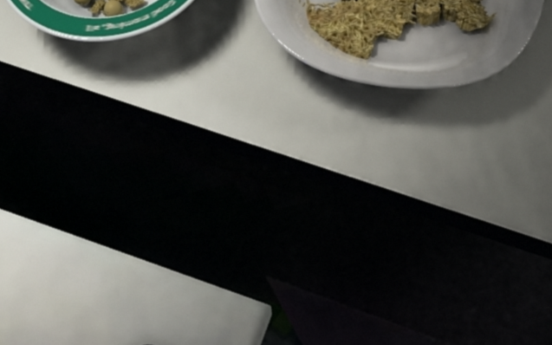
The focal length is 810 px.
Q1. How far apart are the rice near (320, 19) and pixel (371, 178) in real space, point to point? Answer in centimetres.
A1. Roughly 12.9 centimeters in a straight line.

Q2. If I'm looking through this camera, how far away is the rice near (320, 19)? Answer in centimetres.
A2. Close to 60.2 centimeters.

Q3. How far from the camera would you say pixel (371, 178) is? Answer in centimetres.
A3. It's roughly 56.1 centimeters from the lens.

